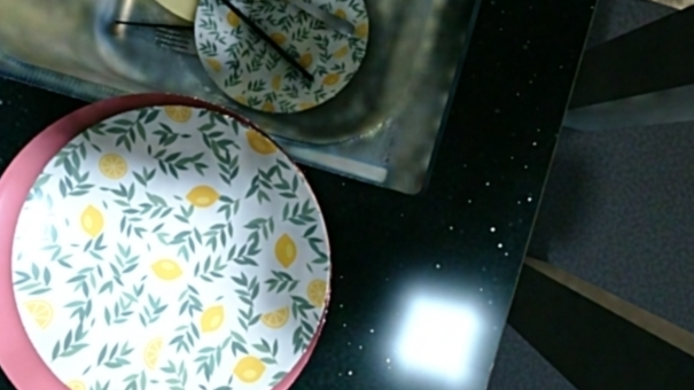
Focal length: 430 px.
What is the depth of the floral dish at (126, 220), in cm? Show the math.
True span ≈ 19.9 cm
Edge pixels: (11, 264), (328, 264)
Span in the image = 328 − 11 = 317 px
Depth = focal length × true span / span in the image = 430 × 19.9 / 317 = 27.0 cm
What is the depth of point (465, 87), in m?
0.29
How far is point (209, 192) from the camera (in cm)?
27.9
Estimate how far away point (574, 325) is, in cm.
73.6
